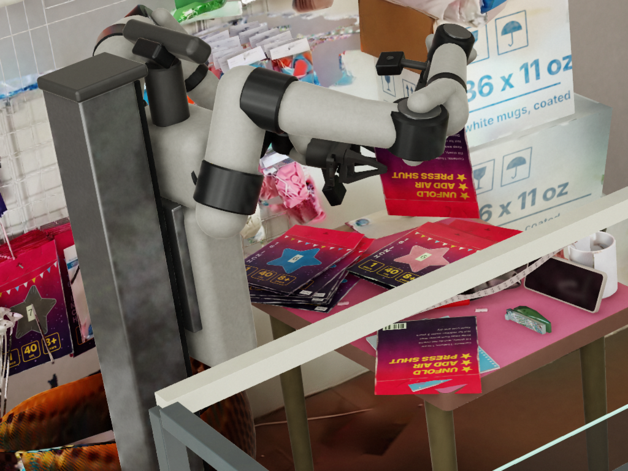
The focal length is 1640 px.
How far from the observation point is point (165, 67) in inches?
97.24

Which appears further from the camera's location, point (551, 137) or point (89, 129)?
point (551, 137)

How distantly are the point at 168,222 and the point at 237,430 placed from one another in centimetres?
87.7

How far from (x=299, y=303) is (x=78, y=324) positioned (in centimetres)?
58.0

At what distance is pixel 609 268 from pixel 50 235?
112.0 cm

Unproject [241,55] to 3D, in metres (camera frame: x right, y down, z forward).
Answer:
(-0.143, -0.354, 3.230)

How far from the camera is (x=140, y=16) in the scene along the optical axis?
279.2cm

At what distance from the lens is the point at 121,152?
7.955 feet

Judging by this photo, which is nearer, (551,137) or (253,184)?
(253,184)

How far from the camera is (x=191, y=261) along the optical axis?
255.6 centimetres

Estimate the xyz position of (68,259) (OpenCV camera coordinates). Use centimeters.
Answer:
(-48.7, 4.8, 326.8)

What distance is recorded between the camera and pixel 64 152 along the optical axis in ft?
8.022

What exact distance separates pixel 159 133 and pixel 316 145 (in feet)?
1.576

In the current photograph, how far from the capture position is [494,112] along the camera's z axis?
3508 mm

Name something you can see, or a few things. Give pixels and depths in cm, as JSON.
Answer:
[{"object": "black phone", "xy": [548, 278], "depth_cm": 289.3}, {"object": "balloon packet", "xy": [456, 353], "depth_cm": 275.1}]

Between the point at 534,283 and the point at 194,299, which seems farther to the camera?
the point at 534,283

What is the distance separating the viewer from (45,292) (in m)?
3.249

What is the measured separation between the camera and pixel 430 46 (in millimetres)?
2675
